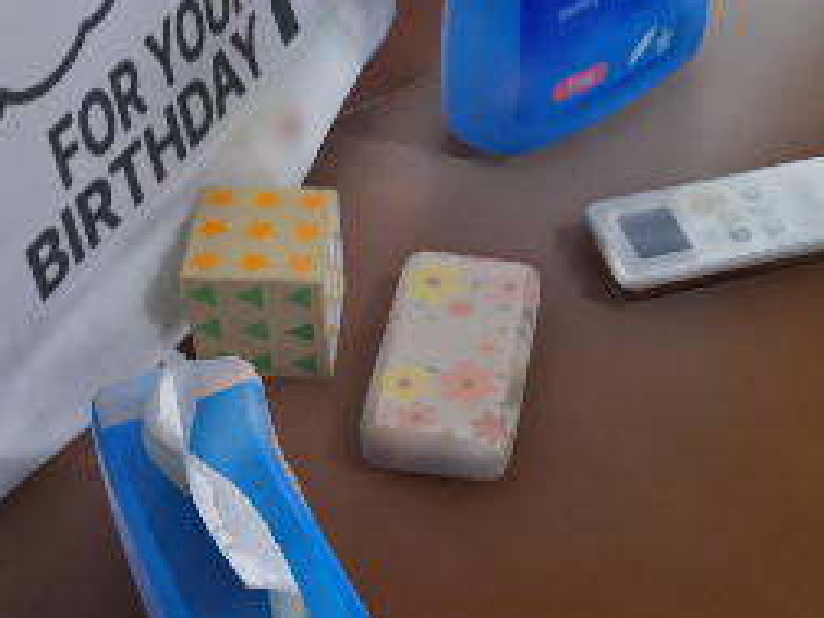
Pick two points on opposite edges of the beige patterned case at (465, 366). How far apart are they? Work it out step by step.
True span ≈ 5.8 cm
Endpoints: (379, 351), (525, 378)
Span in pixels = sqrt((525 - 379)^2 + (378 - 351)^2) = 148 px
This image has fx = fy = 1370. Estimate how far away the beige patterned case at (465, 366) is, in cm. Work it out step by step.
Depth = focal length * true span / span in pixels = 1370 * 5.8 / 148 = 53.7 cm
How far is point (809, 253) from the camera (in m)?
0.59
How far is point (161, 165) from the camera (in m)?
0.52
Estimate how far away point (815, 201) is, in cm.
60.5
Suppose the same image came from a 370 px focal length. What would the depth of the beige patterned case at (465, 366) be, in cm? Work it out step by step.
Depth = focal length * true span / span in pixels = 370 * 5.8 / 148 = 14.5 cm
